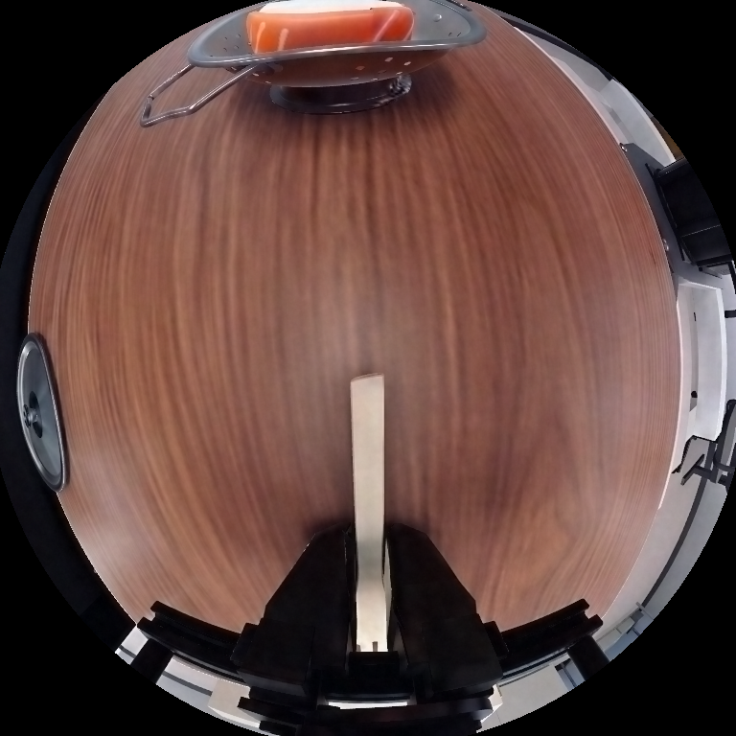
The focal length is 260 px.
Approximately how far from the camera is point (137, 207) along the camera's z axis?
61mm

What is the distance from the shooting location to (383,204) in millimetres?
63

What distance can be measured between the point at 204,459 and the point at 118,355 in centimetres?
5.2

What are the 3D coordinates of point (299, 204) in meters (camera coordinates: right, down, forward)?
(-0.020, -0.047, 0.063)

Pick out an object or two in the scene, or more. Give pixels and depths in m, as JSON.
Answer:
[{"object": "metal colander", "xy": [333, 92], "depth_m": 0.054}]

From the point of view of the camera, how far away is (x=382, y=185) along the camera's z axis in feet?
0.207

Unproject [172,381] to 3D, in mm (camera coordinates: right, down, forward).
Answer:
(-60, 4, 65)

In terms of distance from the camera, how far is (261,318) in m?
0.065

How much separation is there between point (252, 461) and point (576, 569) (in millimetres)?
155

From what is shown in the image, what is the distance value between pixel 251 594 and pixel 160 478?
0.190ft

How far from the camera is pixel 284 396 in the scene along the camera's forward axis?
0.066 metres

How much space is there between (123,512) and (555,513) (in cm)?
17.9

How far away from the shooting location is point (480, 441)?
6.7cm

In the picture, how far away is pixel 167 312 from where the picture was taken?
0.064 meters

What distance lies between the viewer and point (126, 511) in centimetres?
6.7
